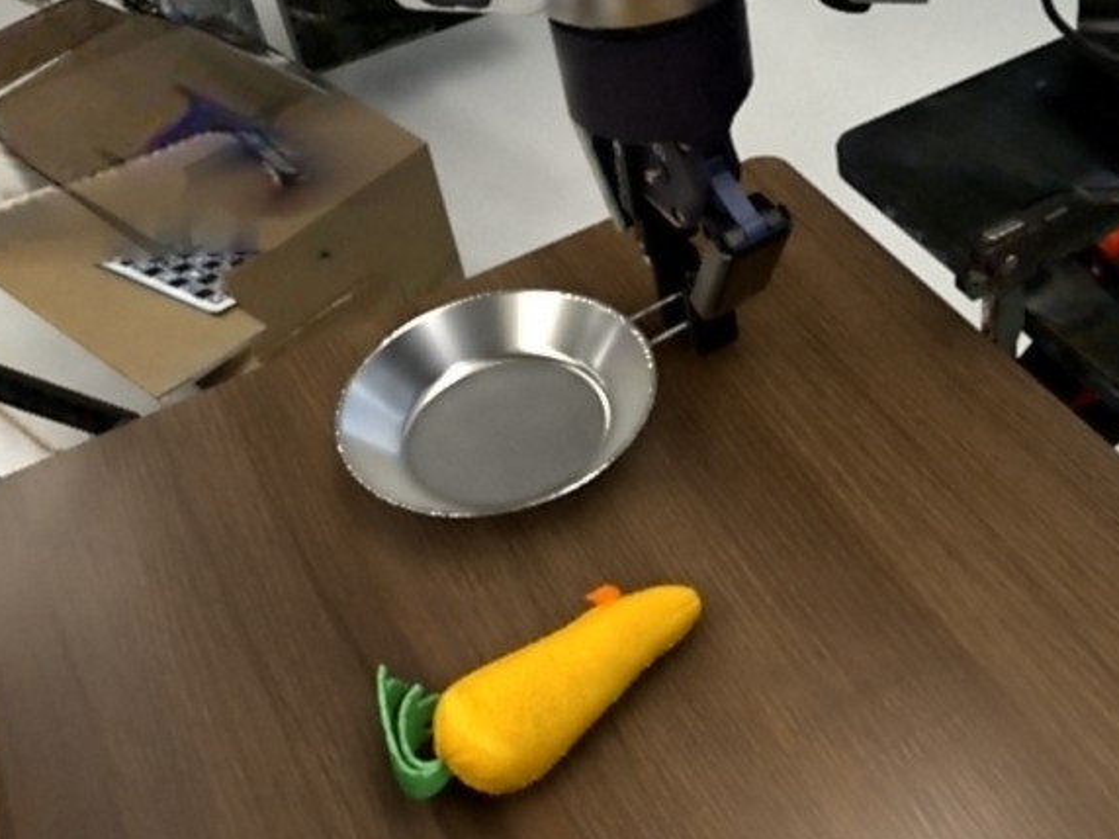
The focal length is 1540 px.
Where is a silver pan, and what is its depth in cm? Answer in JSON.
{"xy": [421, 435], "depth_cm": 66.8}
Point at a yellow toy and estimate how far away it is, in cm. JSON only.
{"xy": [515, 712], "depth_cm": 51.1}
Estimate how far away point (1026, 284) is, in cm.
68.7
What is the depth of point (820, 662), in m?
0.557
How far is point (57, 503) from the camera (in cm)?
67.0
